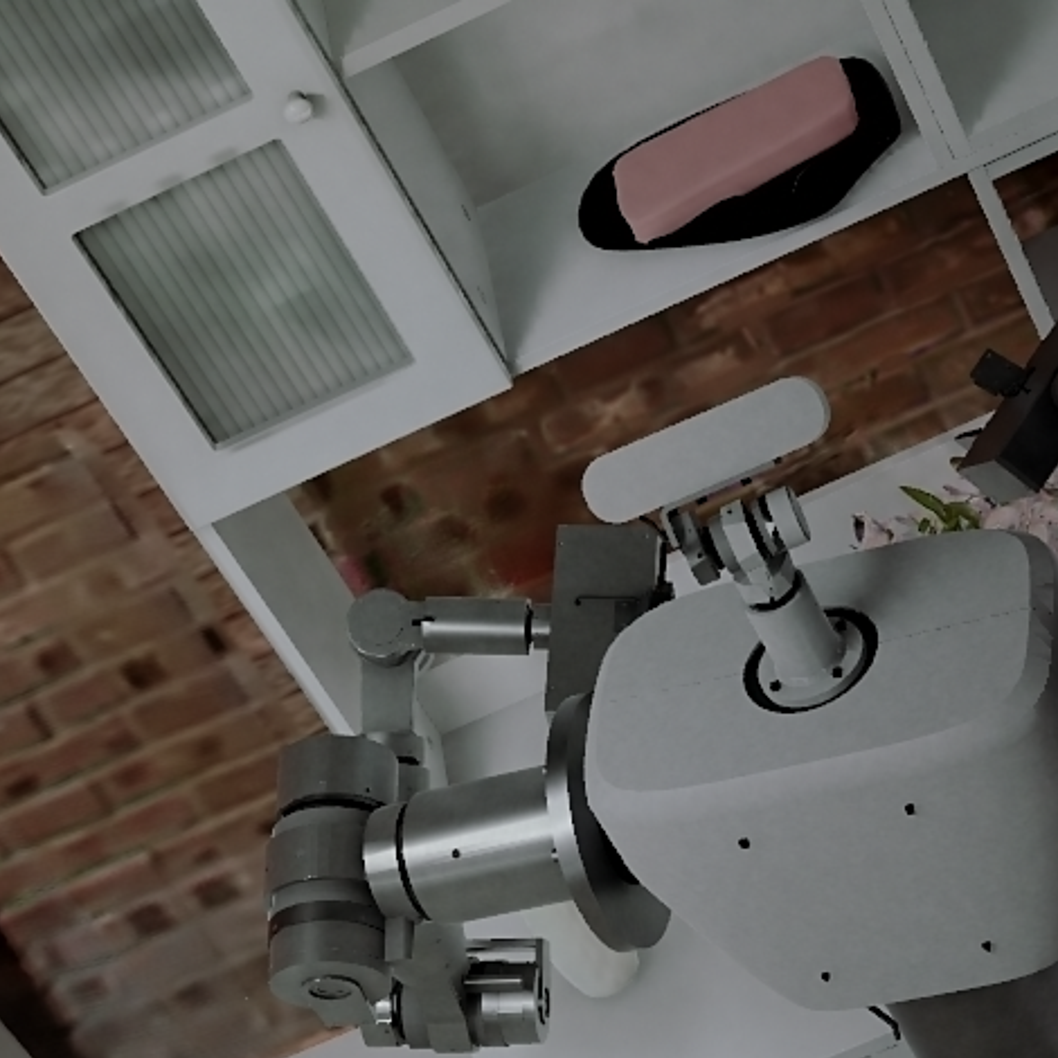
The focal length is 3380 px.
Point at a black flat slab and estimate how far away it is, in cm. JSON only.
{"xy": [849, 163], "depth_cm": 273.4}
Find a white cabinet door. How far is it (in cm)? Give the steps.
Location: (151, 201)
Edges: (27, 293), (351, 103)
Apparent size = √((351 - 27)² + (293 - 103)²) = 376 px
True size ≈ 30.0 cm
Distance = focal length · true size / apparent size = 3380 · 30.0 / 376 = 269.7 cm
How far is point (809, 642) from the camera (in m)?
2.102
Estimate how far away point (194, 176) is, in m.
2.610
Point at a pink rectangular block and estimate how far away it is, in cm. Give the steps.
Location: (658, 169)
Edges: (619, 206), (850, 91)
Apparent size = √((850 - 619)² + (206 - 91)²) = 258 px
True size ≈ 21.3 cm
Distance = focal length · true size / apparent size = 3380 · 21.3 / 258 = 279.0 cm
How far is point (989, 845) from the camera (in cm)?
209.2
